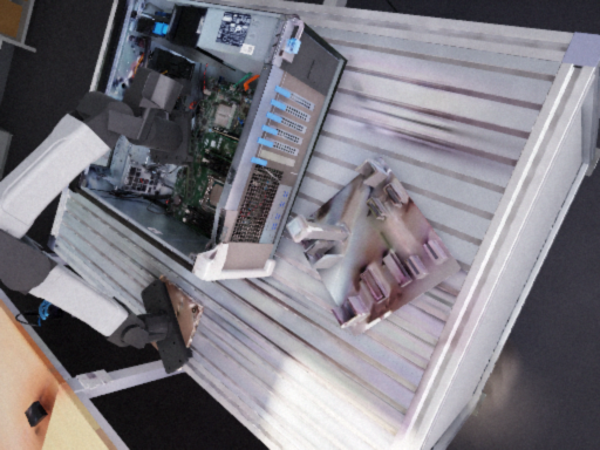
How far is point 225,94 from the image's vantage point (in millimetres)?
875

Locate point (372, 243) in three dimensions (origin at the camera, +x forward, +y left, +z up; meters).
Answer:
(0.689, -0.118, -0.030)

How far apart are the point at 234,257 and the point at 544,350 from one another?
3.379ft

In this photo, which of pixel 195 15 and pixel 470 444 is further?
pixel 470 444

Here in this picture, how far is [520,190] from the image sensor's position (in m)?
0.59

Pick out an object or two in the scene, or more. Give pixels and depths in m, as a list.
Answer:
- grey parts holder tray (381, 220): 0.683 m

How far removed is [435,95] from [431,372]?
1.383 feet

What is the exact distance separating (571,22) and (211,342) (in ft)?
4.49

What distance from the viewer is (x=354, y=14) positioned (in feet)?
2.43

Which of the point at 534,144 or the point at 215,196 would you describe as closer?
the point at 534,144

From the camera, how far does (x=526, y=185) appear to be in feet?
1.91

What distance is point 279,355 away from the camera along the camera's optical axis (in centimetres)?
78.3

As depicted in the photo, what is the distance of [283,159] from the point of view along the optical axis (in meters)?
0.72

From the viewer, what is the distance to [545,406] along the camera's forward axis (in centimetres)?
122.3

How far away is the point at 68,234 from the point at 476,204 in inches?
44.31

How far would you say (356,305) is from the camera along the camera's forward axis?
26.29 inches

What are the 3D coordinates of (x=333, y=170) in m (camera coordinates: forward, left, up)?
(0.745, -0.059, 0.097)

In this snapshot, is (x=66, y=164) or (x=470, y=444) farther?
(x=470, y=444)
